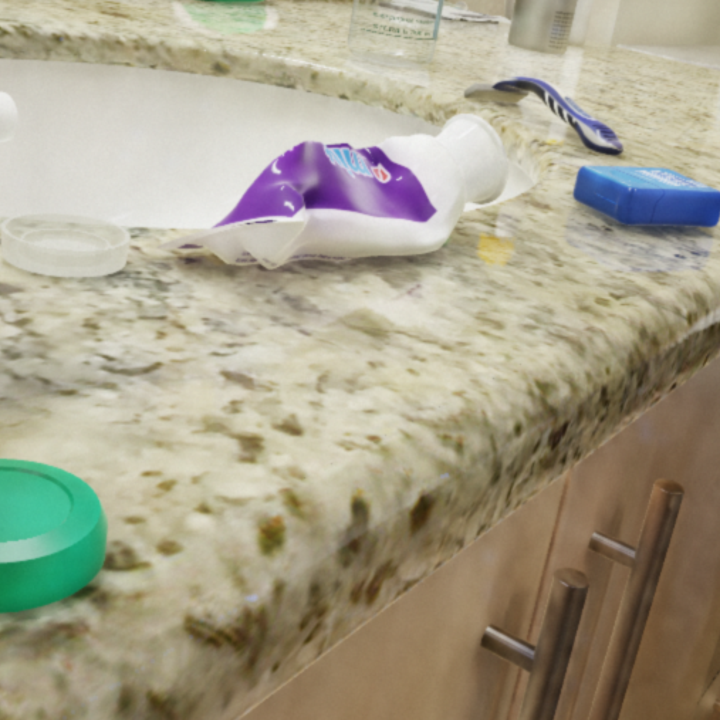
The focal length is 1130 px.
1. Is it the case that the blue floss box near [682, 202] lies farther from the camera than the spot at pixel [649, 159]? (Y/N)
N
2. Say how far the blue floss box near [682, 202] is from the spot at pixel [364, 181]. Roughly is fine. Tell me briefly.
approx 15cm
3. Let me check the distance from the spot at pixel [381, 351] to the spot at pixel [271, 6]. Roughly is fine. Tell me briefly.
They're about 74cm apart.
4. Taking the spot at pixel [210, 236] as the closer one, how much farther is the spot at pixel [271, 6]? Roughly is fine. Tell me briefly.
The gap is 64cm.
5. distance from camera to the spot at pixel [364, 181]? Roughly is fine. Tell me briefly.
It's roughly 35cm from the lens.
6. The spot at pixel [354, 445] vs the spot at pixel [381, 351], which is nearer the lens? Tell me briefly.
The spot at pixel [354, 445] is in front.
